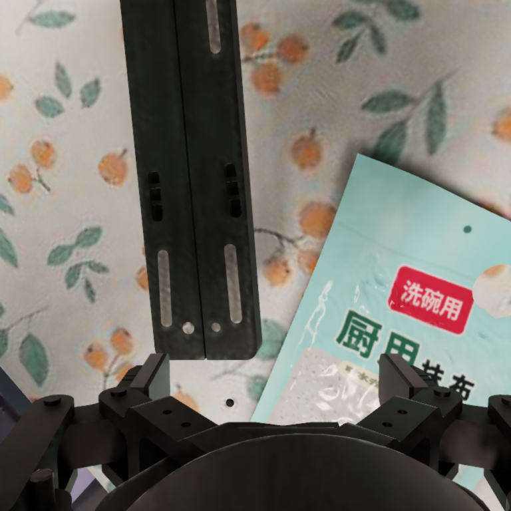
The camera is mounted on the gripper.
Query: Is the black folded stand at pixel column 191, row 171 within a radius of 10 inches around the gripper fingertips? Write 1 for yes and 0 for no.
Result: 1
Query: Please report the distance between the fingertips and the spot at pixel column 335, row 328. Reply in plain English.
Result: 5.6 inches, roughly.
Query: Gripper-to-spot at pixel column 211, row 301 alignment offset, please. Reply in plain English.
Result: Translate 1.3 inches left and 0.6 inches up.
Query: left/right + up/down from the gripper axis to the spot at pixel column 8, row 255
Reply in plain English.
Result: You'd move 8.3 inches left and 0.9 inches up.
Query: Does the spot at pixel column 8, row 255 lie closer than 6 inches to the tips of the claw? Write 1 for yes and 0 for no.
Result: 0
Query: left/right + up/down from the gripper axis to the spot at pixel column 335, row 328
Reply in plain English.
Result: It's 1.9 inches right and 0.8 inches down.
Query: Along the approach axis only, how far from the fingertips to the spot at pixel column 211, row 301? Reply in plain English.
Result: 2.6 inches along the approach axis.
